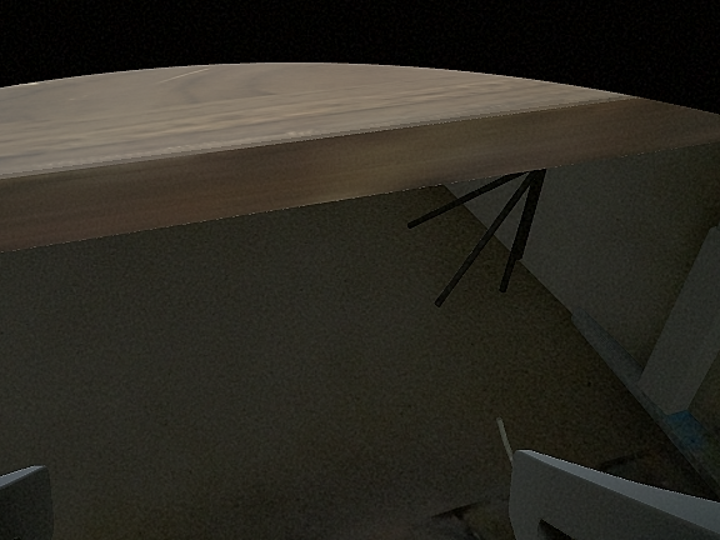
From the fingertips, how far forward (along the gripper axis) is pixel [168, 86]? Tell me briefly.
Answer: Estimated 12.1 cm.
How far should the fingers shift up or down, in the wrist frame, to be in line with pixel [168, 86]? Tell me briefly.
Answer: Around 7.5 cm up, I think.
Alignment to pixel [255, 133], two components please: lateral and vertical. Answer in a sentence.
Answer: Slide 0.9 cm left and 6.2 cm up.
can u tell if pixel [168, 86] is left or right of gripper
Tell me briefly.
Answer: Left, as far as I can tell.
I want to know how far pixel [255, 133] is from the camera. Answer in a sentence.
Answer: The depth is 20.3 cm.
